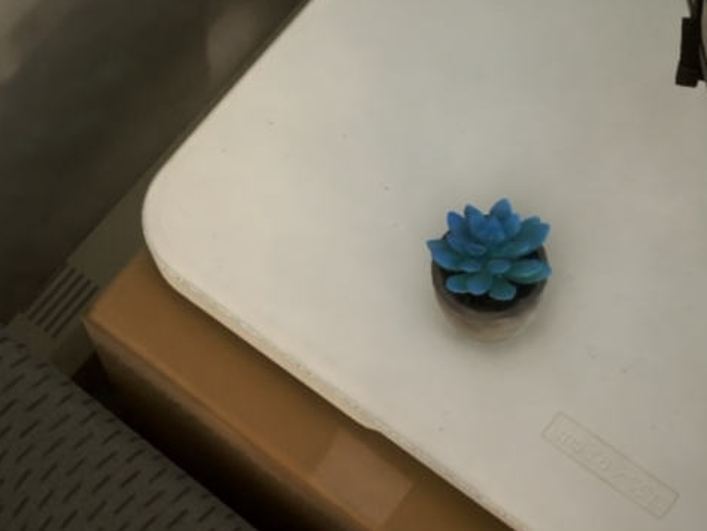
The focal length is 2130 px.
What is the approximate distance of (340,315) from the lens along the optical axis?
115.5cm

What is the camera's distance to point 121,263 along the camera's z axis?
1.688m

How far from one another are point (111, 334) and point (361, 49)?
217 millimetres

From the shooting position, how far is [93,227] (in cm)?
169.4

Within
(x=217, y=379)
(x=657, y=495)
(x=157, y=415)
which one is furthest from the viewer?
(x=157, y=415)

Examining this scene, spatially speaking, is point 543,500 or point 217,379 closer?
point 543,500

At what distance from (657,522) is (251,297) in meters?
0.249

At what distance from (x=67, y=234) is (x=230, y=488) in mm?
397

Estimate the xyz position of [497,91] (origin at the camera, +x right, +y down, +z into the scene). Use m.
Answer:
(0.081, -0.098, 1.205)

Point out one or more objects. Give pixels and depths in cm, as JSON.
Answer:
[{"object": "blue succulent", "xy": [497, 251], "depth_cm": 108.6}]

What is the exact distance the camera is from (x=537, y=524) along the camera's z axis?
1105 millimetres

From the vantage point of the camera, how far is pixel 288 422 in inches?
46.27

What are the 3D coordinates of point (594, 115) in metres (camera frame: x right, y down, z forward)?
(0.135, -0.084, 1.196)

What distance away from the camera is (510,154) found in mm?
1189

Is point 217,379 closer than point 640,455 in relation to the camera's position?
No

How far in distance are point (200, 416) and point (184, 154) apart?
0.150 m

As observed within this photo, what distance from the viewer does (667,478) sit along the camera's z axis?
111.0 centimetres

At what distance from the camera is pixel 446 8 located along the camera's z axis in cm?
122.8
